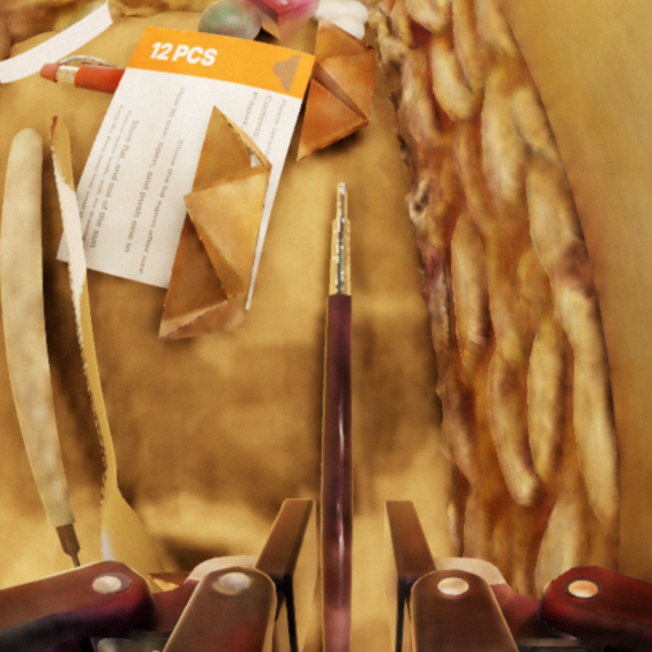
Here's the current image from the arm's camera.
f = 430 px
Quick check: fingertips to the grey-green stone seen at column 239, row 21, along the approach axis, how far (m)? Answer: Something like 0.02 meters.
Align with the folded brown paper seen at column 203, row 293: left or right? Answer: Left, no doubt.
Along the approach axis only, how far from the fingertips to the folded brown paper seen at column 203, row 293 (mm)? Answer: I'd say 11 millimeters.
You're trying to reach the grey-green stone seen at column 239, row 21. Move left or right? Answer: I'd say left.
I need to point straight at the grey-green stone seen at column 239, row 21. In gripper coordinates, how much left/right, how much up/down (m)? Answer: Move the gripper 0.04 meters to the left and 0.16 meters up.
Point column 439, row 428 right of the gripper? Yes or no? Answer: Yes
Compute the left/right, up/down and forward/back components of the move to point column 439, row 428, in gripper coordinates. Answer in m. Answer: In gripper coordinates, the offset from the fingertips to point column 439, row 428 is 0.03 meters to the right, 0.02 meters up and 0.03 meters forward.
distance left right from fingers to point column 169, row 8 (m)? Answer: That's 0.08 meters to the left.
